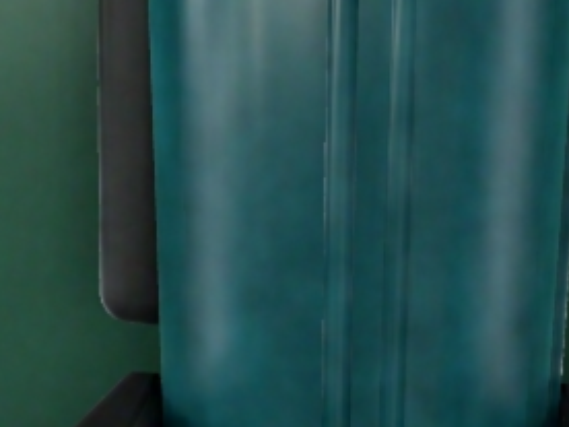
### Can you tell how far the spot at pixel x=258, y=174 is from the camera? A rough figure will do.
9 centimeters

### Can you tell if the spot at pixel x=520, y=219 is more than 4.2 centimeters away from the camera?
yes

### Report the depth value at the spot at pixel x=442, y=95. A rough figure will do.
8 centimeters

### At what distance from the camera does the spot at pixel x=514, y=77 appear? A rough figure will do.
9 centimeters

